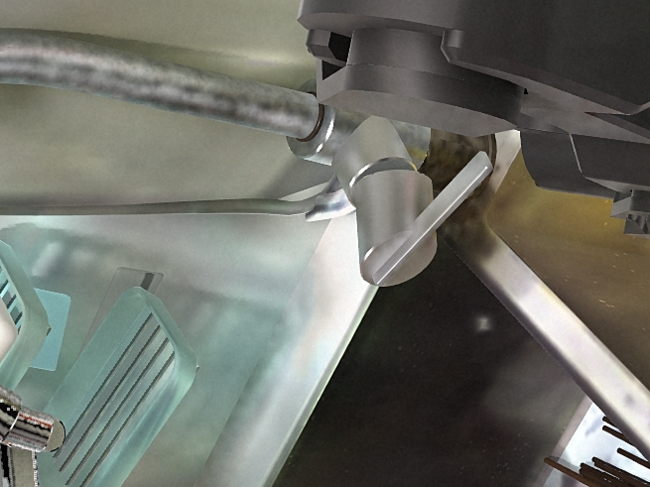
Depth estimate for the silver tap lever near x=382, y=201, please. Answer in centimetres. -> 78.2 centimetres
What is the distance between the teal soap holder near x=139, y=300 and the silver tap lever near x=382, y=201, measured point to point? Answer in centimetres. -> 21.1 centimetres
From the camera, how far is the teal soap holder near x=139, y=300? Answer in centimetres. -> 93.4 centimetres
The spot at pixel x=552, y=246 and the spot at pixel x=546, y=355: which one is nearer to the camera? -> the spot at pixel x=552, y=246
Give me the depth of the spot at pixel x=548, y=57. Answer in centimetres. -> 28.8 centimetres
